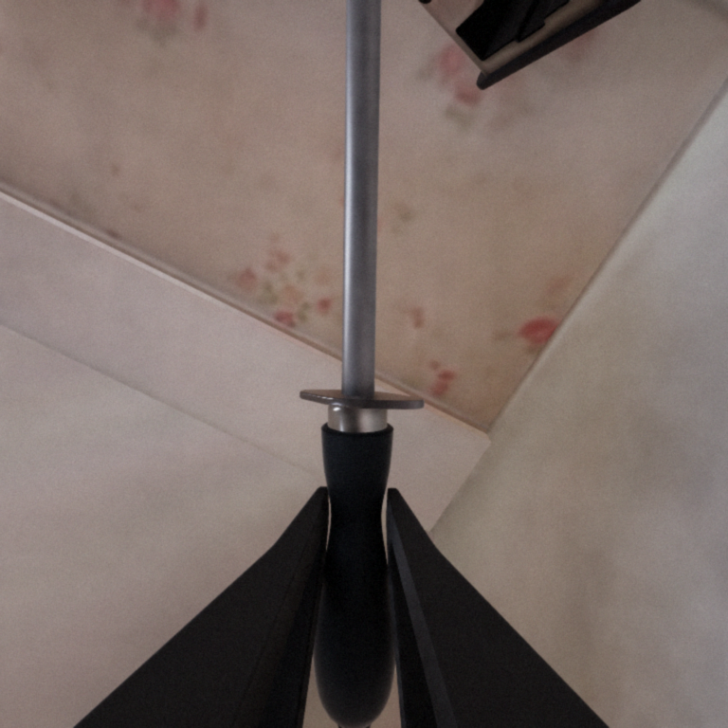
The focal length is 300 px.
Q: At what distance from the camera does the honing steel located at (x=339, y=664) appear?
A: 8.3 cm
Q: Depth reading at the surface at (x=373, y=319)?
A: 8.9 cm
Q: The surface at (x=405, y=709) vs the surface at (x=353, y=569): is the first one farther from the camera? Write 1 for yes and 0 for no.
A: 0
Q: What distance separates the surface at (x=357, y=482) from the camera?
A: 8.4 cm
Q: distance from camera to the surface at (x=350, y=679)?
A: 8.3 cm
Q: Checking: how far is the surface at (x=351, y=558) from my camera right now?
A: 8.6 cm
